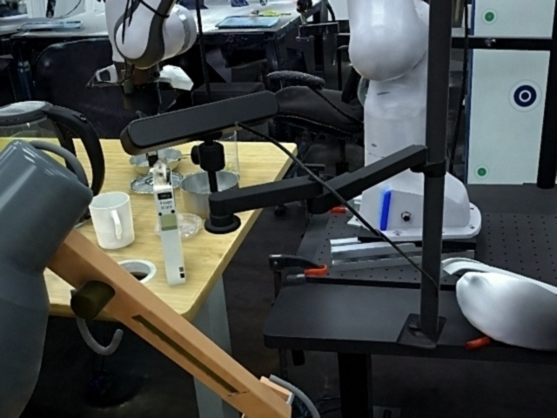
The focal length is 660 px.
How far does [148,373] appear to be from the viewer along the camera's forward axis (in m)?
2.031

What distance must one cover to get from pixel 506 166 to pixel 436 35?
7.317 feet

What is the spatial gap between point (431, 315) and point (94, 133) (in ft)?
2.222

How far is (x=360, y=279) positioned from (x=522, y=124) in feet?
6.430

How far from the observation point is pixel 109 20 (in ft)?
4.147

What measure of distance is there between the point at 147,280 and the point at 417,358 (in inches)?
46.55

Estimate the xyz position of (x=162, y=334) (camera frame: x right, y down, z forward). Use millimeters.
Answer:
(-80, 86, 451)

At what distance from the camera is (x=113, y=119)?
2.137m

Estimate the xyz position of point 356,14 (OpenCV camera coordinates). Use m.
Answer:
(0.121, -0.302, 1.020)

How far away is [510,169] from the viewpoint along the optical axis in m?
2.871

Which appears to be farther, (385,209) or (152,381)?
(152,381)

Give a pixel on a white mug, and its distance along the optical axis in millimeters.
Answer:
[115, 235], 1165 millimeters

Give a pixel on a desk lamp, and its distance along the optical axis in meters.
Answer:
(52, 211), 0.350 meters

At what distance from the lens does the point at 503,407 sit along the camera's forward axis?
5.868 feet

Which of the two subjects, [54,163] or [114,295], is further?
[114,295]

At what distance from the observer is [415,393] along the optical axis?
6.122ft

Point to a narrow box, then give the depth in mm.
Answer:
(172, 250), 1026 mm

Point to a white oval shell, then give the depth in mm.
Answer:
(513, 300), 923 mm

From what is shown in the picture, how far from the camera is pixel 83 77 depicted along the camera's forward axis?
2117 mm

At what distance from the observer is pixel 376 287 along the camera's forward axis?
3.727ft

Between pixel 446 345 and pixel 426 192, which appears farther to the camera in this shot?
pixel 446 345
